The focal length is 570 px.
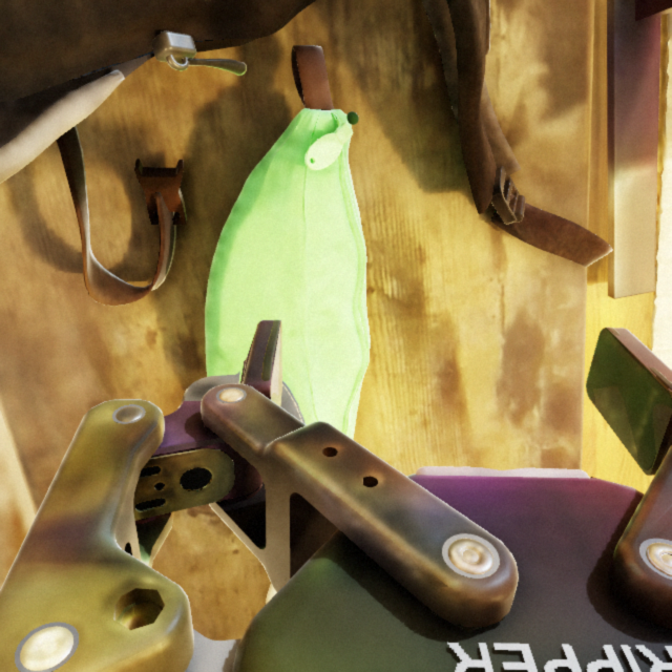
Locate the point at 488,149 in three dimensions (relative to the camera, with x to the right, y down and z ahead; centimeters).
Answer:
(7.6, -9.3, 28.5)

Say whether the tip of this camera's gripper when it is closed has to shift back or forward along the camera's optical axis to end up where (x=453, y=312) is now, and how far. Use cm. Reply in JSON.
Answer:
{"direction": "forward", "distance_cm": 16.5}

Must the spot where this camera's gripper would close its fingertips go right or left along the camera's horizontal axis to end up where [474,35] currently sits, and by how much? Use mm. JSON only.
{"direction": "right", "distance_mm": 26}

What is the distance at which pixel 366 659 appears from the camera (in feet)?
0.22

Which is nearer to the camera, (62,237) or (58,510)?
(58,510)

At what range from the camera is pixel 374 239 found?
0.32 meters

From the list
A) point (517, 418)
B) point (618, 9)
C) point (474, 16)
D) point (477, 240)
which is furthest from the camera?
point (618, 9)

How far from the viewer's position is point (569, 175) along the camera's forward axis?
1.035ft

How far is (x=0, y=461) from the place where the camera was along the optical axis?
0.37m

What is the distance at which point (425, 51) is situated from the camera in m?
0.29

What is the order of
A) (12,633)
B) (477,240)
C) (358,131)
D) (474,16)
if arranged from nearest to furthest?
(12,633), (474,16), (358,131), (477,240)

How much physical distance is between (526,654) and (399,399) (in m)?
0.28

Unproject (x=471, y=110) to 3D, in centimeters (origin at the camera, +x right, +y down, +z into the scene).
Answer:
(6.0, -9.9, 25.1)

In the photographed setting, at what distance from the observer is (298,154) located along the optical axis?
9.89 inches

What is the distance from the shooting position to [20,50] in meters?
0.15

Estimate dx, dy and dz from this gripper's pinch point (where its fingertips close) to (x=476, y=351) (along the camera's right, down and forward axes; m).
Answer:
(0.056, 0.009, 0.173)

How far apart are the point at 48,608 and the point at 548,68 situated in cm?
32.1

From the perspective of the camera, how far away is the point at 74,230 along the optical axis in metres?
0.31

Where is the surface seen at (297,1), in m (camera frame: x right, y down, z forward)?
(-0.014, -0.125, 0.214)

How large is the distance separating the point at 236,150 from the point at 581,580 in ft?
0.89

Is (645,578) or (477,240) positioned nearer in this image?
(645,578)

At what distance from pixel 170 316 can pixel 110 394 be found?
0.200ft

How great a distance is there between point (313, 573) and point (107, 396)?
11.48 inches

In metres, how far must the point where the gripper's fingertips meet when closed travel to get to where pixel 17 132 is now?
0.14

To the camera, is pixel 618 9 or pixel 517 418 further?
pixel 618 9

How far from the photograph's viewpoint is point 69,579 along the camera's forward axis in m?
0.07

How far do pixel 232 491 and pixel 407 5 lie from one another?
26.5 cm
